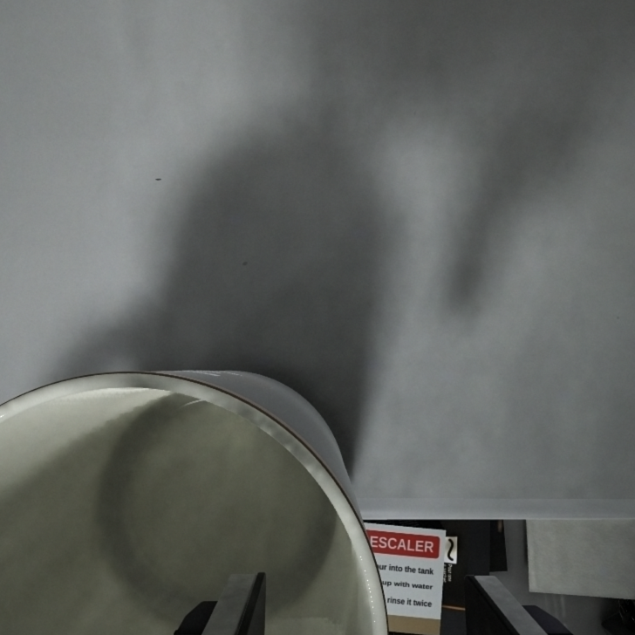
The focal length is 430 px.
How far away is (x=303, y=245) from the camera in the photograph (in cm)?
17.1

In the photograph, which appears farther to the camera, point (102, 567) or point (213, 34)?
point (213, 34)

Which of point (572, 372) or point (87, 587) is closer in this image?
point (87, 587)

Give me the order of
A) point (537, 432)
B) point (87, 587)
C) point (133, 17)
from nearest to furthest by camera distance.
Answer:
point (87, 587), point (537, 432), point (133, 17)

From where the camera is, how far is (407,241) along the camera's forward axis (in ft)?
0.561

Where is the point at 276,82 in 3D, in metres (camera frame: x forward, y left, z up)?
(0.179, 0.017, 0.097)

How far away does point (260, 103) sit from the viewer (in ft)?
0.584

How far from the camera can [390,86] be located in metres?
0.178

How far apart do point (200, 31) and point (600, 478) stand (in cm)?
23.9

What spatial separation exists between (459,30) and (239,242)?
0.423 feet

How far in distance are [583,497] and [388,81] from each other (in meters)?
0.180

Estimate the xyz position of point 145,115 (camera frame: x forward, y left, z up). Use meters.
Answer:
(0.178, 0.071, 0.083)

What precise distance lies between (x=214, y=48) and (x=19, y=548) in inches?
7.40

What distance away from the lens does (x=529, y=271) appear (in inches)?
6.66

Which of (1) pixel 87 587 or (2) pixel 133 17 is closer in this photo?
(1) pixel 87 587

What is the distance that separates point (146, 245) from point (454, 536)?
31.2cm

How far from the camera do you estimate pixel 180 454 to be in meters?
0.149

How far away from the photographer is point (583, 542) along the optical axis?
1.058ft

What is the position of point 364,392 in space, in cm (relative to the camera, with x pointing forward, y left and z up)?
(16.4, -1.8, -2.9)

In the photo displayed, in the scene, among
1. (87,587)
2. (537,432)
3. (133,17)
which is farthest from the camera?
(133,17)

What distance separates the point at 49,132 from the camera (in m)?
0.177

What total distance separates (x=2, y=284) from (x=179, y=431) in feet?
0.310

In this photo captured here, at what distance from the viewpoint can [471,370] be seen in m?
0.165
